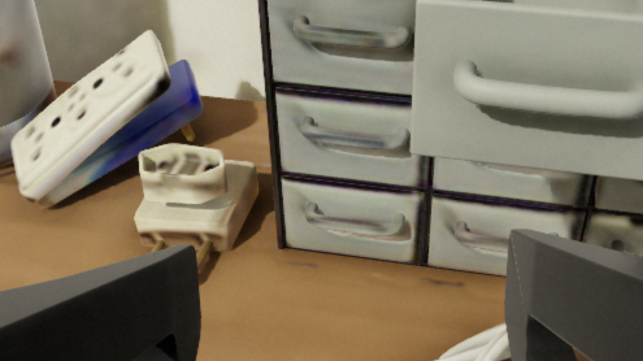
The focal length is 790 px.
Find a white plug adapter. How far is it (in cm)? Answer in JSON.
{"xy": [174, 211], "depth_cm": 30.0}
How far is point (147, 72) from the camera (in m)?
0.321
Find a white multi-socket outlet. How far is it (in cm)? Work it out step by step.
Position in the image: (138, 78)
Endpoints: (22, 194), (192, 68)
Size in the image = √((192 − 22)² + (194 − 68)²) = 212 px
Physical size ≈ 9.1 cm
Distance from the camera = focal length × physical size / size in the image = 790 × 9.1 / 212 = 33.9 cm
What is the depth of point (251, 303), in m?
0.284
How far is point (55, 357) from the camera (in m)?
0.067
